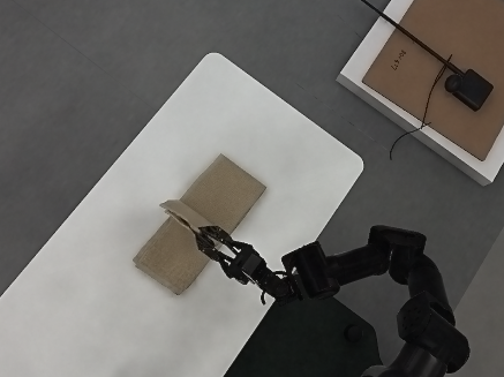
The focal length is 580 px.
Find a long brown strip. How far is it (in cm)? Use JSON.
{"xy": [205, 204], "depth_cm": 162.9}
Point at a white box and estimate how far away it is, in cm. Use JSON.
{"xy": [496, 156], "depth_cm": 269.5}
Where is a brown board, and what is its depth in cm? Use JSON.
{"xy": [496, 40], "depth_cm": 282.3}
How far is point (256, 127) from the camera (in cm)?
176.3
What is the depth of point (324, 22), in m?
2.762
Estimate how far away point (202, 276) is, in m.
1.635
